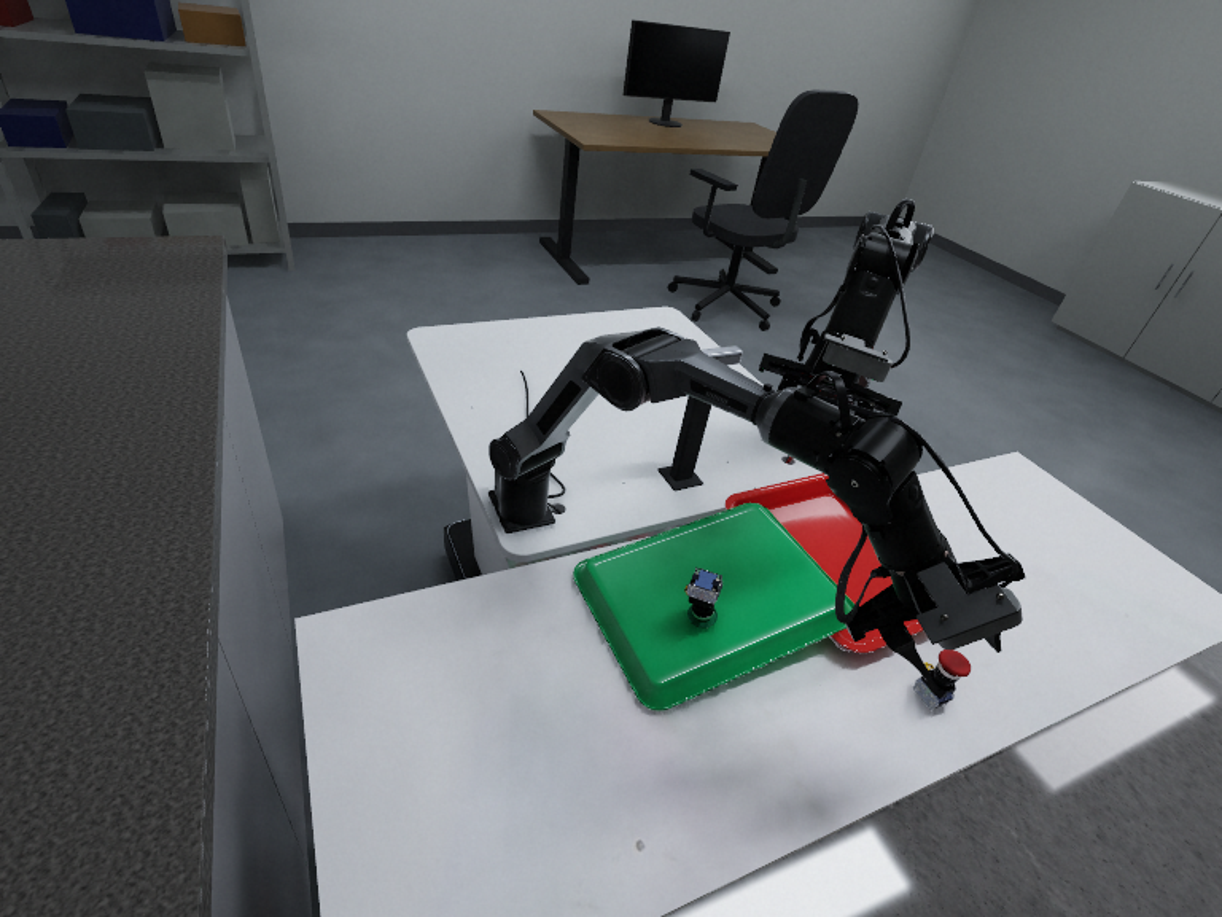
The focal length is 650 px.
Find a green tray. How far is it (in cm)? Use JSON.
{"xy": [761, 628], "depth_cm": 81.2}
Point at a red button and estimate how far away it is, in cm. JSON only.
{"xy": [945, 686], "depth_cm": 78.8}
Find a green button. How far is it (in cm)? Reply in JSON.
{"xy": [707, 616], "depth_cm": 79.8}
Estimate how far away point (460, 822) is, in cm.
63.3
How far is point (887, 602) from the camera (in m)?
0.61
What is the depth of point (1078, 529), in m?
1.14
